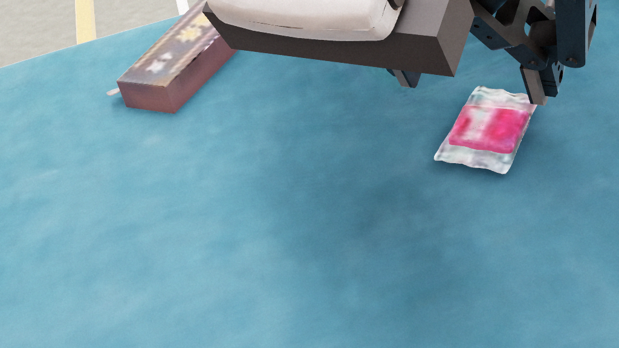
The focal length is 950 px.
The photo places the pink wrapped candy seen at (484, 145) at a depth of 507 millimetres.
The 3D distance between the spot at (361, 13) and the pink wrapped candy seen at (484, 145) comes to 235 millimetres.
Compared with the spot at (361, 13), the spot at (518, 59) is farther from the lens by 139 millimetres.
